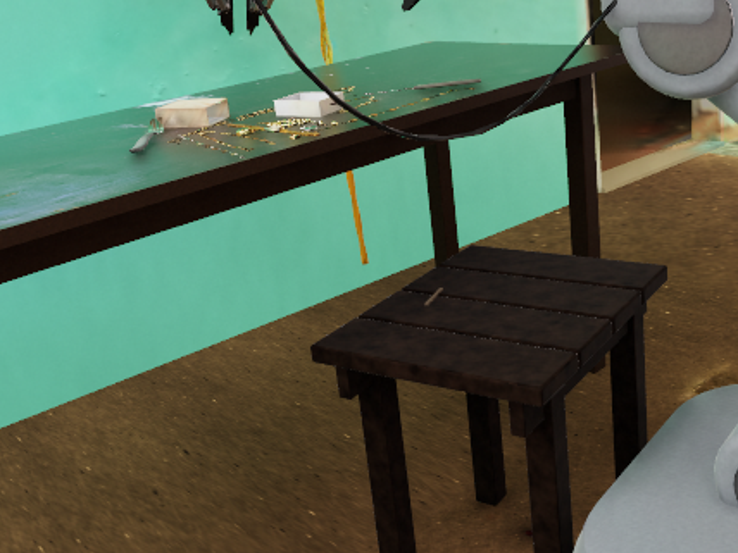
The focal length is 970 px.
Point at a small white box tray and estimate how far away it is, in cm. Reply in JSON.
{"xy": [309, 109], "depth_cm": 143.8}
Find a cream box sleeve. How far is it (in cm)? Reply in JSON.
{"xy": [173, 114], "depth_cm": 145.2}
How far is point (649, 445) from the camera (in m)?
1.282
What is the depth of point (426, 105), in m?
1.438
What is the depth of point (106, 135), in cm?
145.9
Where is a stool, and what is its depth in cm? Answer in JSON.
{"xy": [500, 297], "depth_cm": 135.5}
